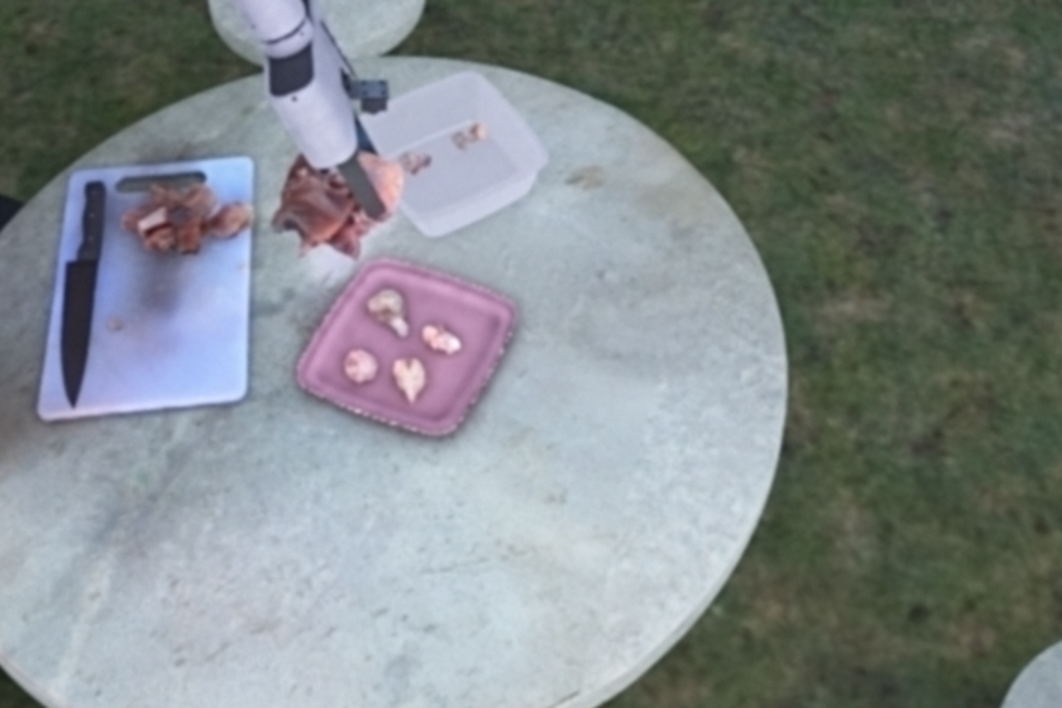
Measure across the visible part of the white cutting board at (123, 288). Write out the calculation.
Real span ≈ 18.9 cm
Endpoints: (55, 286), (247, 292)
Apparent span = √((247 - 55)² + (292 - 286)²) = 192 px
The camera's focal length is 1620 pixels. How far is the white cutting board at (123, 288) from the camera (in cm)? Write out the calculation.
Distance from the camera = focal length · real span / apparent span = 1620 · 18.9 / 192 = 159.5 cm
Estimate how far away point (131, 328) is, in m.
1.568
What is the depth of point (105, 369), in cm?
153.4
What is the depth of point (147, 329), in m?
1.567
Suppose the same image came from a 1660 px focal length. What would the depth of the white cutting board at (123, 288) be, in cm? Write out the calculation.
Distance from the camera = focal length · real span / apparent span = 1660 · 18.9 / 192 = 163.4 cm
